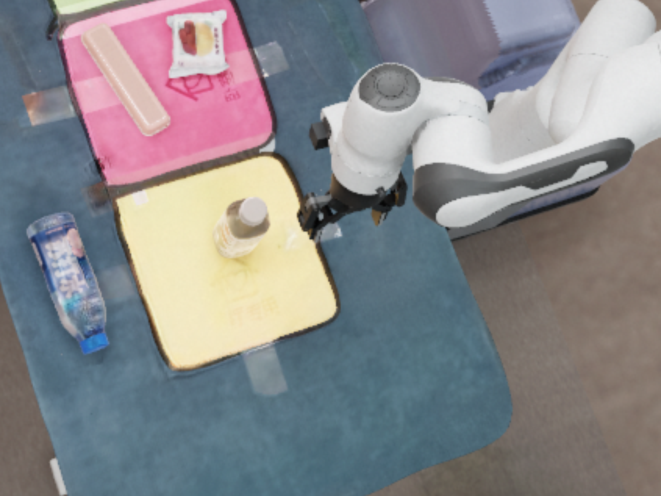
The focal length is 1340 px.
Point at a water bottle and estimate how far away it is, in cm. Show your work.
Position in the image: (77, 273)
Edge pixels: (46, 216), (90, 336)
Span in pixels = √((90 − 46)² + (336 − 216)²) = 128 px
Actual span ≈ 18.5 cm
Depth = focal length × actual span ÷ span in pixels = 1340 × 18.5 ÷ 128 = 193.7 cm
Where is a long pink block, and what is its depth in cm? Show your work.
Position in the image: (100, 36)
Edge pixels: (92, 28), (159, 129)
Span in pixels = √((159 − 92)² + (129 − 28)²) = 121 px
Actual span ≈ 19.2 cm
Depth = focal length × actual span ÷ span in pixels = 1340 × 19.2 ÷ 121 = 212.6 cm
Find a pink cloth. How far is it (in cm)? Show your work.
Position in the image: (230, 113)
Edge pixels: (31, 122), (278, 43)
Span in pixels = √((278 − 31)² + (122 − 43)²) = 259 px
Actual span ≈ 41.7 cm
Depth = focal length × actual span ÷ span in pixels = 1340 × 41.7 ÷ 259 = 215.7 cm
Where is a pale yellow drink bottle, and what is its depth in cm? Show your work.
Position in the image: (242, 235)
Edge pixels: (220, 217), (257, 242)
Span in pixels = √((257 − 220)² + (242 − 217)²) = 45 px
Actual span ≈ 6.7 cm
Depth = focal length × actual span ÷ span in pixels = 1340 × 6.7 ÷ 45 = 199.5 cm
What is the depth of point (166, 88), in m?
2.132
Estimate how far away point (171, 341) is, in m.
2.007
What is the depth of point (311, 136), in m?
1.733
